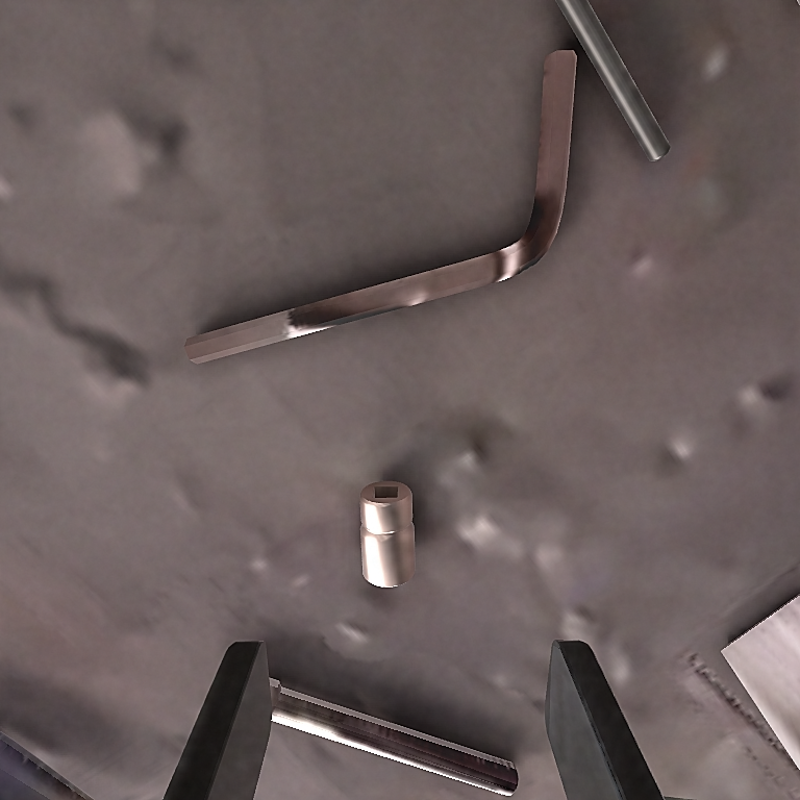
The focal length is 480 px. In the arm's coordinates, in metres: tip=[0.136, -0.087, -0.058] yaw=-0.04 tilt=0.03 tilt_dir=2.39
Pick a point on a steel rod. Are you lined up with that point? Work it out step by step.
Steel rod: at (438, 760)
Spot straight below the gripper: (408, 556)
Gap right in the picture ≈ 0.010 m
Gap up in the picture ≈ -0.077 m
Picture right, in the arm's axes = (cos(yaw), sin(yaw)) = (cos(-0.04), sin(-0.04)) = (0.999, -0.040)
Picture up, in the arm's axes = (-sin(yaw), cos(yaw)) = (0.040, 0.999)
Move = gap right × picture right + gap up × picture up = 0.010 × (0.999, -0.040) + (-0.077) × (0.040, 0.999) = (0.007, -0.077) m
New position = tip + move = (0.136, -0.087) + (0.007, -0.077) = (0.143, -0.164) m
Length of the move = √(0.007² + (-0.077)²) = 0.077 m
Lined up (within 0.02 m)? 0.077 ≥ 0.02, so no
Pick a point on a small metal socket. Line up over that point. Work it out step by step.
Small metal socket: at (380, 522)
Spot straight below the gripper: (408, 556)
Gap right in the picture ≈ -0.007 m
Gap up in the picture ≈ 0.012 m
Picture right, in the arm's axes = (cos(yaw), sin(yaw)) = (cos(-0.04), sin(-0.04)) = (0.999, -0.040)
Picture up, in the arm's axes = (-sin(yaw), cos(yaw)) = (0.040, 0.999)
Move = gap right × picture right + gap up × picture up = -0.007 × (0.999, -0.040) + 0.012 × (0.040, 0.999) = (-0.007, 0.012) m
New position = tip + move = (0.136, -0.087) + (-0.007, 0.012) = (0.129, -0.075) m
Length of the move = √((-0.007)² + 0.012²) = 0.014 m
Lined up before the move (within 0.02 m)? 0.014 < 0.02, so yes
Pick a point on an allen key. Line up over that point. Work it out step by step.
Allen key: at (553, 130)
Spot straight below the gripper: (408, 556)
Gap right in the picture ≈ 0.031 m
Gap up in the picture ≈ 0.104 m
Picture right, in the arm's axes = (cos(yaw), sin(yaw)) = (cos(-0.04), sin(-0.04)) = (0.999, -0.040)
Picture up, in the arm's axes = (-sin(yaw), cos(yaw)) = (0.040, 0.999)
Move = gap right × picture right + gap up × picture up = 0.031 × (0.999, -0.040) + 0.104 × (0.040, 0.999) = (0.035, 0.103) m
New position = tip + move = (0.136, -0.087) + (0.035, 0.103) = (0.171, 0.016) m
Length of the move = √(0.035² + 0.103²) = 0.109 m
Lined up before the move (within 0.02 m)? 0.109 ≥ 0.02, so no
